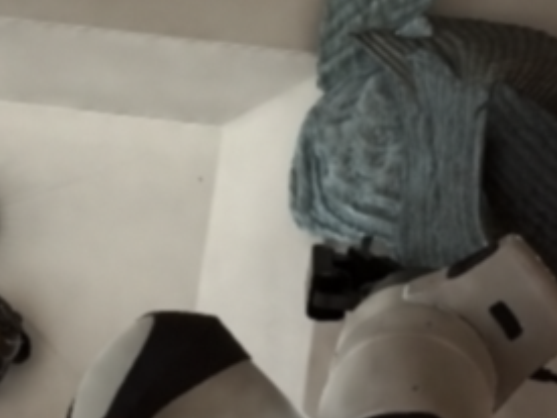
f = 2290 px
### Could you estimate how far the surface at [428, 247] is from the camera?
1.40 meters

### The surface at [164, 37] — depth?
1.55 meters

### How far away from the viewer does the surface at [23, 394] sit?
1.59 meters

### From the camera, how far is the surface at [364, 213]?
1.47 meters

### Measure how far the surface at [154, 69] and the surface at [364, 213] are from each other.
0.21 meters

